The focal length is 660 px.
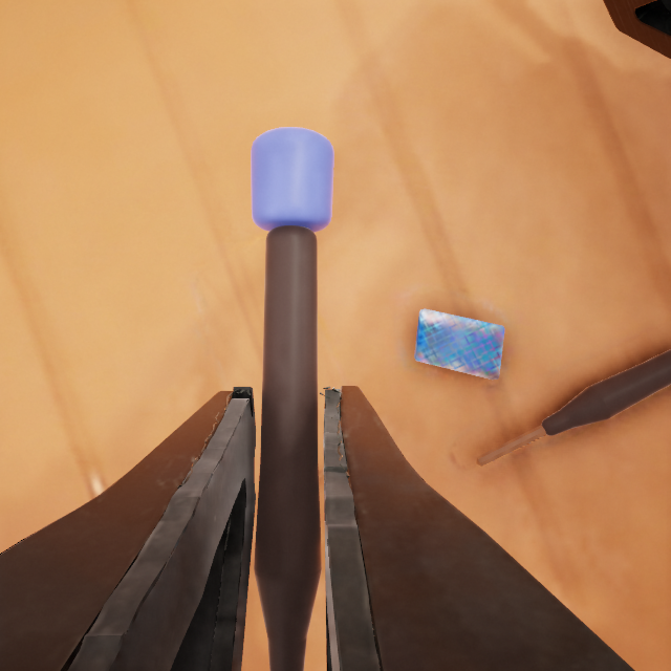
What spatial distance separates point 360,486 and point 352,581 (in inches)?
0.61

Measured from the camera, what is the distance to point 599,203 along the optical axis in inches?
7.51

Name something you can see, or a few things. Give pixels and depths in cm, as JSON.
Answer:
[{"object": "dark handled screwdriver", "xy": [627, 387], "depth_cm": 17.8}]

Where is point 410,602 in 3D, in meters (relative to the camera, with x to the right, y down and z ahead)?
(0.005, 0.019, 0.046)

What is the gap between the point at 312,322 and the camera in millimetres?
99

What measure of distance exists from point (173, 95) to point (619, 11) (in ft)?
0.397

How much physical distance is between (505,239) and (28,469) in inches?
5.94

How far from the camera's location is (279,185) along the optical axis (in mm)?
96

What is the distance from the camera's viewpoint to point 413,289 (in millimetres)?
189

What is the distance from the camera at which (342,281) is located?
0.620 ft

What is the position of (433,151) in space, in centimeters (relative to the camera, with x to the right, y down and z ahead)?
(2.8, -5.3, 19.1)

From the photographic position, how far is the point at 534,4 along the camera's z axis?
0.634 ft

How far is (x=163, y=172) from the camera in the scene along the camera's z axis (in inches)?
7.47

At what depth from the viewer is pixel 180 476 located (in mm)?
68

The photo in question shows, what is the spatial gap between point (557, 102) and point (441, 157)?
0.038m
